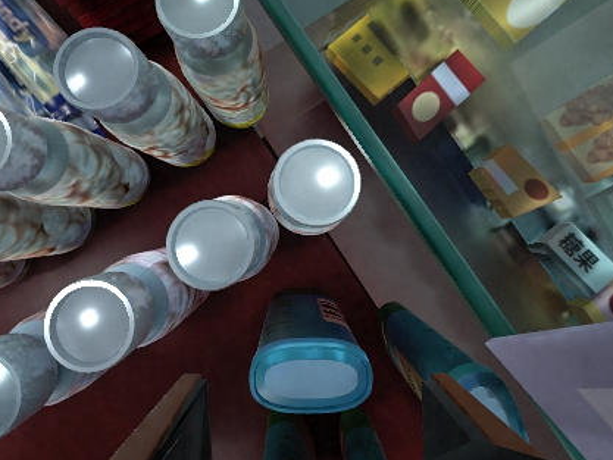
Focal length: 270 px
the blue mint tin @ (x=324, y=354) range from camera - 3.7 inches.
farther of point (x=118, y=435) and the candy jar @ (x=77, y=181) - Point (x=118, y=435).
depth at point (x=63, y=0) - 4.0 inches.
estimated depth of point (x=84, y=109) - 3.2 inches.
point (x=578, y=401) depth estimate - 3.0 inches.
